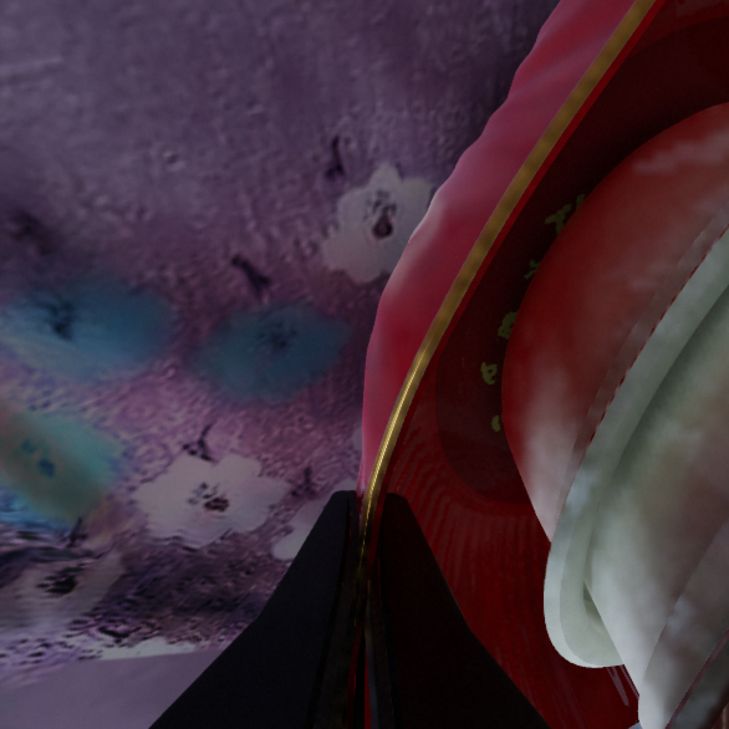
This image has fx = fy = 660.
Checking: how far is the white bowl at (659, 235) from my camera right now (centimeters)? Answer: About 9.7 cm
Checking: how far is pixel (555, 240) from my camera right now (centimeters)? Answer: About 12.3 cm
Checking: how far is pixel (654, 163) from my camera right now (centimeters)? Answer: About 11.0 cm
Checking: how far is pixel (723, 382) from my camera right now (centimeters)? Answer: About 8.1 cm
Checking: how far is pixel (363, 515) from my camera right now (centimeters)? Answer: About 6.5 cm
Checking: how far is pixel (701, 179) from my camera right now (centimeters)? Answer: About 9.7 cm
